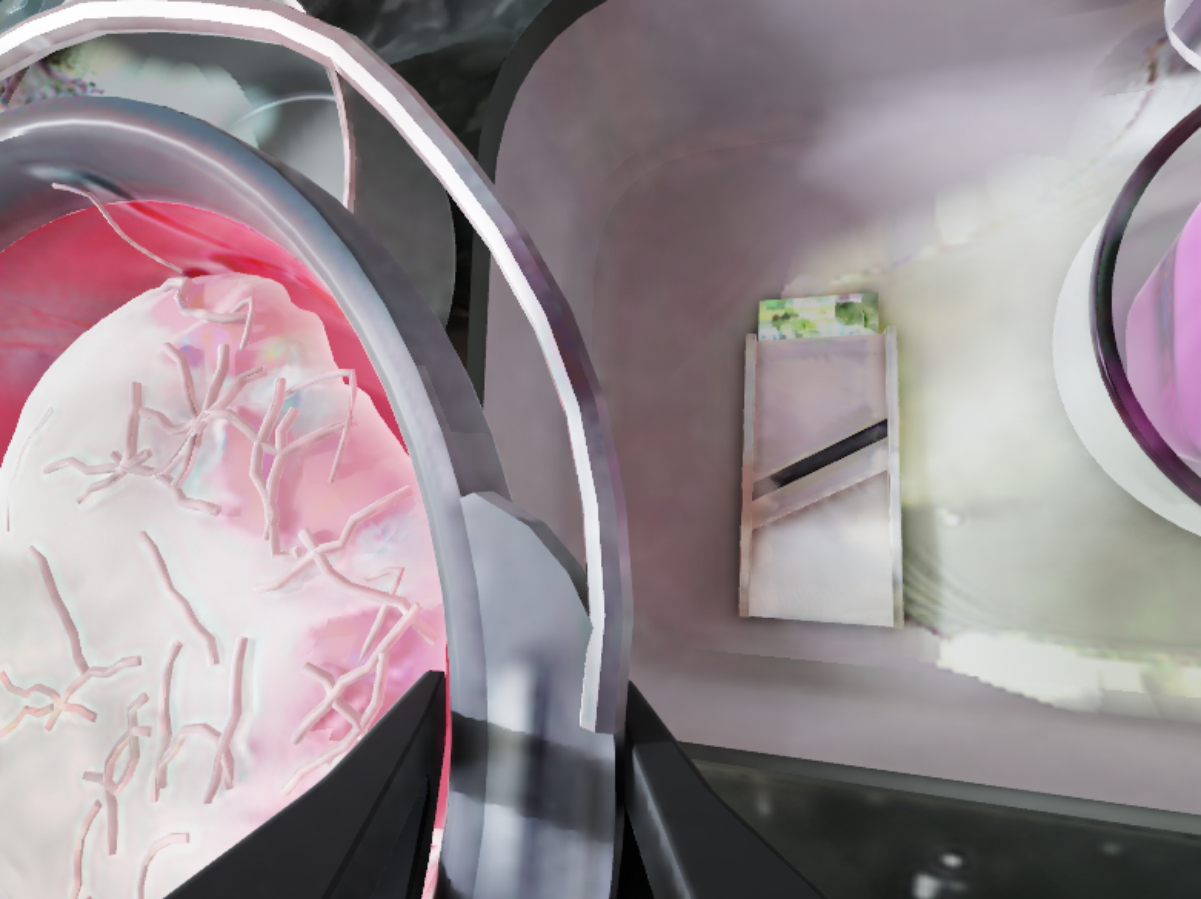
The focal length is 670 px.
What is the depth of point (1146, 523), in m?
0.35
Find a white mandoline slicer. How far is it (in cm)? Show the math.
Location: (818, 458)
Opposite edges: (821, 296), (821, 622)
Size in pixels = 622 - 296 = 326 px
Actual size ~ 19.4 cm
Depth = focal length * actual size / size in pixels = 670 * 19.4 / 326 = 39.9 cm
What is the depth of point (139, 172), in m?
0.13
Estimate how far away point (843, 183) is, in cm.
41.4
